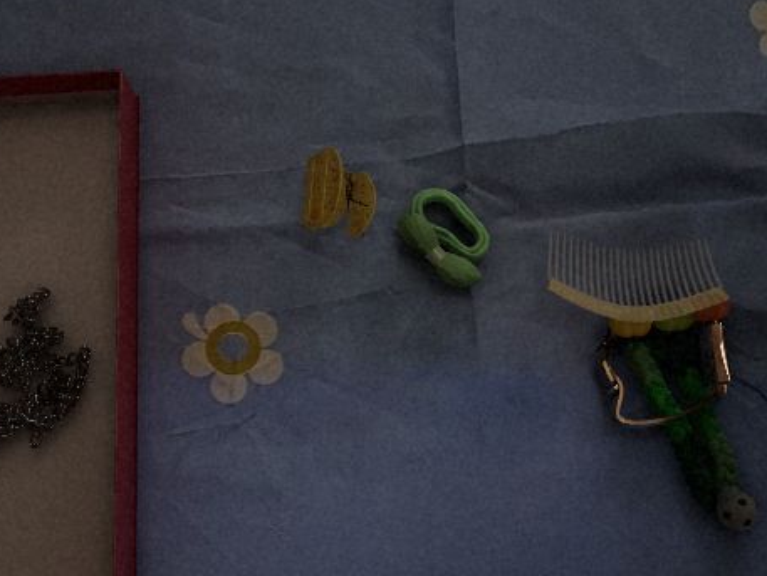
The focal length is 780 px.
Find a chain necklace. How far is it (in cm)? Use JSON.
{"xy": [27, 412], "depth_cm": 35.0}
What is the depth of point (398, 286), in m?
0.38
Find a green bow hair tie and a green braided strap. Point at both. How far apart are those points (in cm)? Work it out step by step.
Green bow hair tie: pixel (428, 235), depth ≈ 36.7 cm
Green braided strap: pixel (727, 486), depth ≈ 35.3 cm
Offset across the image ≈ 17.7 cm
Depth offset = 36.7 - 35.3 = 1.4 cm
Total distance = √(offset across the image² + depth offset²) = √(17.7² + 1.4²) = 17.8 cm
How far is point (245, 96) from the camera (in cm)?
40.5
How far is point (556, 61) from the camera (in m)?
0.41
